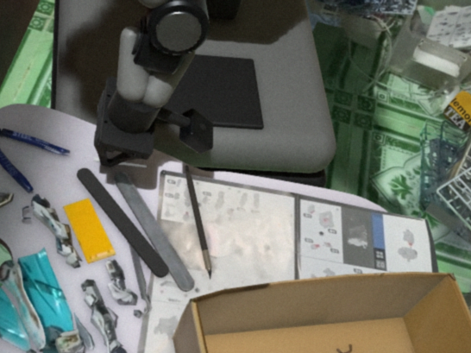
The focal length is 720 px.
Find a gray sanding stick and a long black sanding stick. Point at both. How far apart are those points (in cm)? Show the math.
Gray sanding stick: pixel (129, 196), depth ≈ 92.4 cm
Long black sanding stick: pixel (131, 232), depth ≈ 89.4 cm
Gap in the image plane ≈ 4.5 cm
Depth gap = 92.4 - 89.4 = 3.0 cm
Straight-line distance = √(gap in the image plane² + depth gap²) = √(4.5² + 3.0²) = 5.4 cm
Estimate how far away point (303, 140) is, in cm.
118.0
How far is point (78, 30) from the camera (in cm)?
122.9
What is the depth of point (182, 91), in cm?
118.2
